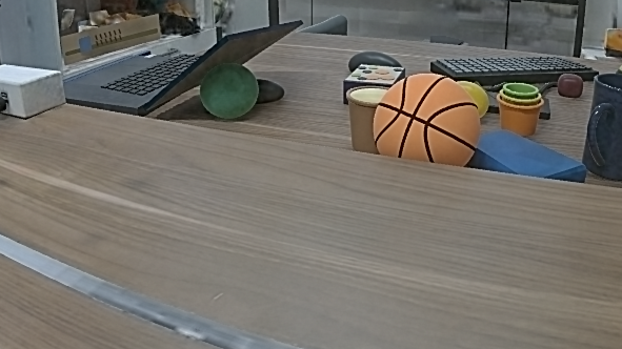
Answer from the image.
- estimated width of the green ball at [218, 89]: 8.0 centimetres.
- the green ball at [218, 89] camera depth: 69.3 centimetres.
- range to the dark blue mug at [612, 130]: 50.5 centimetres.
